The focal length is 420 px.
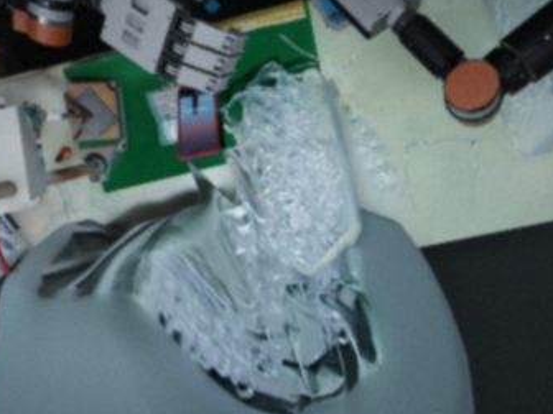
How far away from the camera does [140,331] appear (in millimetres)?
797

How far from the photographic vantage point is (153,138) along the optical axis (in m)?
0.887

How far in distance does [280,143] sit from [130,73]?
0.343 metres

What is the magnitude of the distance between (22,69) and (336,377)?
5.072 feet

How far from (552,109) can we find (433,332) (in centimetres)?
49.4

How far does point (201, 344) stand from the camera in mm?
877

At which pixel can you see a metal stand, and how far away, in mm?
(9, 168), 598 mm

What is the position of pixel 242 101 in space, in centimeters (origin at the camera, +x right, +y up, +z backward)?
(-6.6, 20.5, -81.8)

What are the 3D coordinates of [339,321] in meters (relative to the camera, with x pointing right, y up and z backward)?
(0.133, -0.242, -0.901)

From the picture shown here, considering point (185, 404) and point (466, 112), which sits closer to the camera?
point (466, 112)

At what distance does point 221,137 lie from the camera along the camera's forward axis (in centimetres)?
87.7

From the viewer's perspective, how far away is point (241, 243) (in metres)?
0.875

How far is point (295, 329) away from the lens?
3.120ft

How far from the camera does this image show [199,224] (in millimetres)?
841

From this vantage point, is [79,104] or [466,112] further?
[79,104]

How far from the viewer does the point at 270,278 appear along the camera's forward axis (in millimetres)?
908

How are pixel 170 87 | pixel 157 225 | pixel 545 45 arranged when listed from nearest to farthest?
pixel 545 45 → pixel 157 225 → pixel 170 87

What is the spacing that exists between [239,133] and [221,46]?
239mm

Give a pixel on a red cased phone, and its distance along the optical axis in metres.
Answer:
[204,130], 0.788 metres
